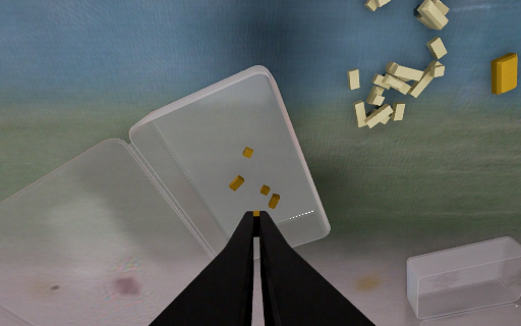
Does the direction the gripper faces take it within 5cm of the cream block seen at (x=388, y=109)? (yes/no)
No.

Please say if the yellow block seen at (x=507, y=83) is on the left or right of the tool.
right

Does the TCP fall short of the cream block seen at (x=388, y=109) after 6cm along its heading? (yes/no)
No.

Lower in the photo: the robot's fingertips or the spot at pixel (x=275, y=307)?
The spot at pixel (x=275, y=307).

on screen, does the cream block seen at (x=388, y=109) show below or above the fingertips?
Above.

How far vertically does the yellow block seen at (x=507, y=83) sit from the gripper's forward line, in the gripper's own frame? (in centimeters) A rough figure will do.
up by 5

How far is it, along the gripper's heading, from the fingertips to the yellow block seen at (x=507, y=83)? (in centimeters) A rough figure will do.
3

